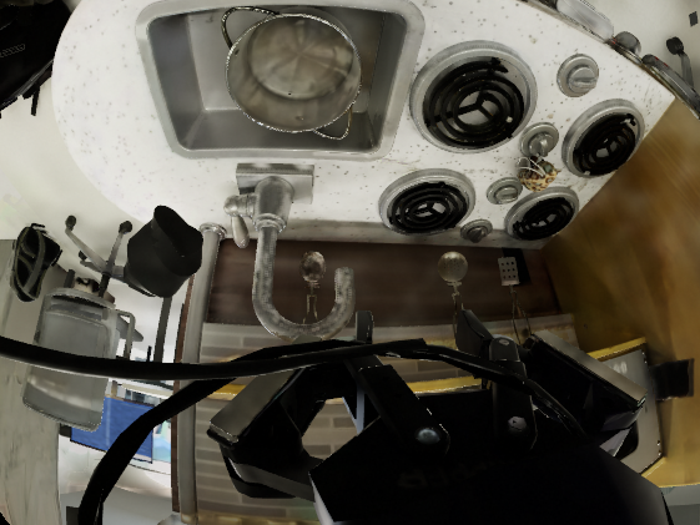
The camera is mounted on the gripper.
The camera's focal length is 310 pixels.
The camera sees pixel (695, 306) at a depth of 19.8cm.
The desk chair seen at (89, 337) has a depth from the camera of 103.7cm.
Measured from the camera, the faucet seen at (343, 313) is 28.7cm away.
